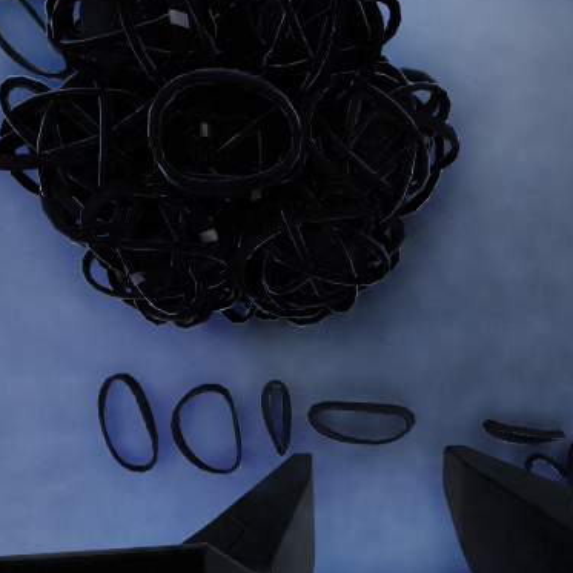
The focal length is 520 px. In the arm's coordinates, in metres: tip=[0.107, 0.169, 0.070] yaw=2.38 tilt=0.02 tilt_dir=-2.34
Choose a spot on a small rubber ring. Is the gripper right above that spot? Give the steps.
Small rubber ring: pixel (410, 418)
Where the gripper would land: (371, 448)
Gap right in the picture ≈ 0.009 m
Gap up in the picture ≈ 0.008 m
Picture right, in the arm's axes = (cos(yaw), sin(yaw)) = (cos(2.38), sin(2.38)) = (-0.724, 0.690)
Picture up, in the arm's axes = (-sin(yaw), cos(yaw)) = (-0.690, -0.724)
Move = gap right × picture right + gap up × picture up = 0.009 × (-0.724, 0.690) + 0.008 × (-0.690, -0.724) = (-0.012, 0.000) m
New position = tip + move = (0.107, 0.169) + (-0.012, 0.000) = (0.095, 0.169) m
Length of the move = √((-0.012)² + 0.000²) = 0.012 m
Lined up (within 0.02 m)? 0.012 < 0.02, so yes
